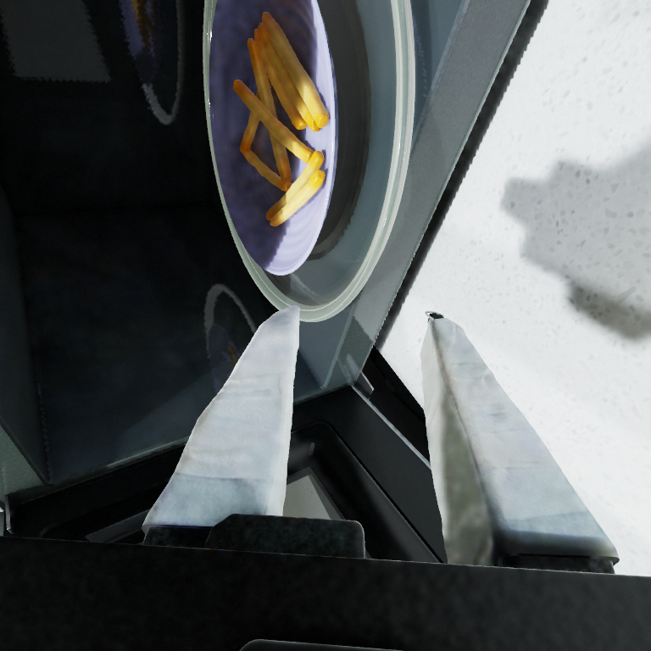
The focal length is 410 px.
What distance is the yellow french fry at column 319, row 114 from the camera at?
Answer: Estimated at 22.4 centimeters.
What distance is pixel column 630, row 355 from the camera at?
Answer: Estimated at 19.1 centimeters.
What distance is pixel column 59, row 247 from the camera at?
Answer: Estimated at 39.5 centimeters.
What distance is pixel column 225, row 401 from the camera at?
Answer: Estimated at 7.9 centimeters.
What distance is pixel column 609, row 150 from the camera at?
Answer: Estimated at 17.8 centimeters.
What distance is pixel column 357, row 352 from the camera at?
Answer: Estimated at 32.8 centimeters.
